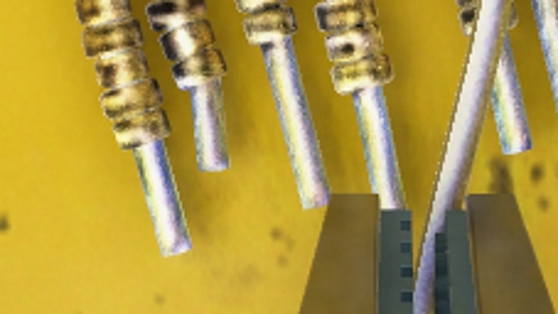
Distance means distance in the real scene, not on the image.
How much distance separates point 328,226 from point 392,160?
0.129 feet

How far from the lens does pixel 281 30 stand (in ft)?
0.549

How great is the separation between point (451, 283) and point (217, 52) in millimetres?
56

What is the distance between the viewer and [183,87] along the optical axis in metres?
0.170

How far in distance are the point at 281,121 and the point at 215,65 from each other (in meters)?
0.010

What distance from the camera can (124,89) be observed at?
169mm

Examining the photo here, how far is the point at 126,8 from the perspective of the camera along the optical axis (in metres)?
0.170

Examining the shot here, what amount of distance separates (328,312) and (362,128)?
5.4cm

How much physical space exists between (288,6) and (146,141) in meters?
0.023

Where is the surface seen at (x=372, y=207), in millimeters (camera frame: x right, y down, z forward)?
(9, 5, 135)

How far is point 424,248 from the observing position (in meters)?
0.143

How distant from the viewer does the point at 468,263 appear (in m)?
0.127

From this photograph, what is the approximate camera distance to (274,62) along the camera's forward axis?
0.169 meters

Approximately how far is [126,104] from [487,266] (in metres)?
0.059

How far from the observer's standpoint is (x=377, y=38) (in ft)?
0.549

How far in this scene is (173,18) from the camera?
167 mm

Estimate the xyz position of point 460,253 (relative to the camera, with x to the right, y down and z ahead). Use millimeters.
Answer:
(16, 9, 128)

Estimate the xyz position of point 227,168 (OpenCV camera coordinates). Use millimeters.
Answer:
(-6, 1, 172)
